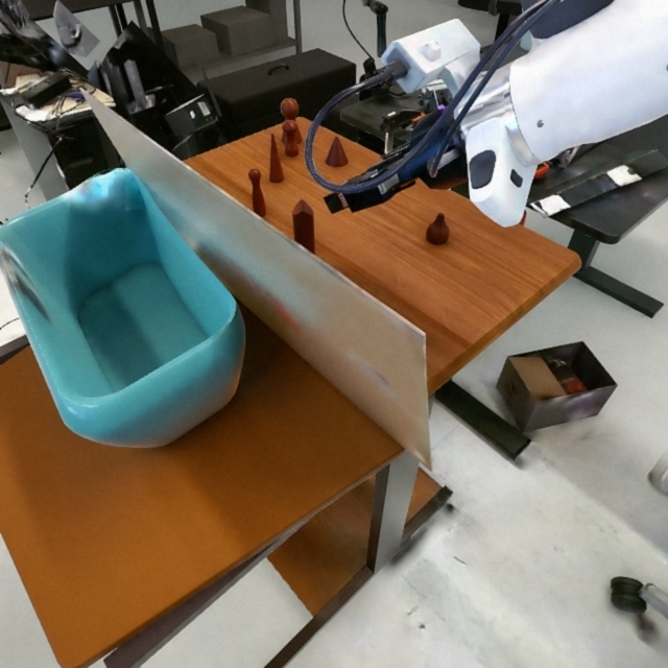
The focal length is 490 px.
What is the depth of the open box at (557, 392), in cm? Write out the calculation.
Physical size ~ 20.7 cm
Edges: (547, 347), (565, 422)
Apparent size = sqrt((565 - 547)**2 + (422 - 347)**2) = 77 px
Distance from the camera = focal length * physical size / apparent size = 490 * 20.7 / 77 = 131.7 cm
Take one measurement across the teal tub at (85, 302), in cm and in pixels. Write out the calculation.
Physical size ~ 21.3 cm
Edges: (36, 357), (209, 269)
Apparent size = sqrt((209 - 36)**2 + (357 - 269)**2) = 194 px
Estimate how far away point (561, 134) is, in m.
0.395
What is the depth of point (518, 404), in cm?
132.3
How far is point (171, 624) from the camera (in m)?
0.507
